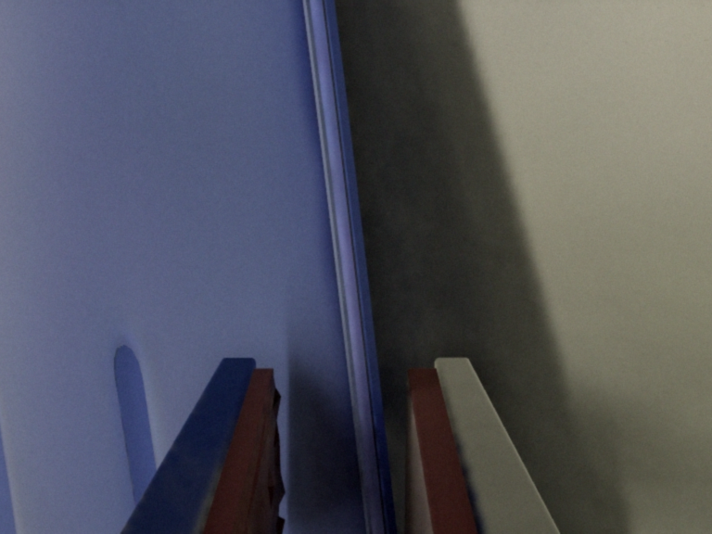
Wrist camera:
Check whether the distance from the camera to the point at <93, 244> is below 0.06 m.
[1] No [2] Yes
1
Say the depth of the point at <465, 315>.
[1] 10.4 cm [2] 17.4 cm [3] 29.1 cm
1
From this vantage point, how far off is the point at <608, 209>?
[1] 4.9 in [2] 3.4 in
2
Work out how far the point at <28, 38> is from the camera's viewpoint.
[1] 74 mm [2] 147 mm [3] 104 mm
2
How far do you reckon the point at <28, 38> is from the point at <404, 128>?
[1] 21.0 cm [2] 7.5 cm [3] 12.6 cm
2
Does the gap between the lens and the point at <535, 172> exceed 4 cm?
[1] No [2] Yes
2
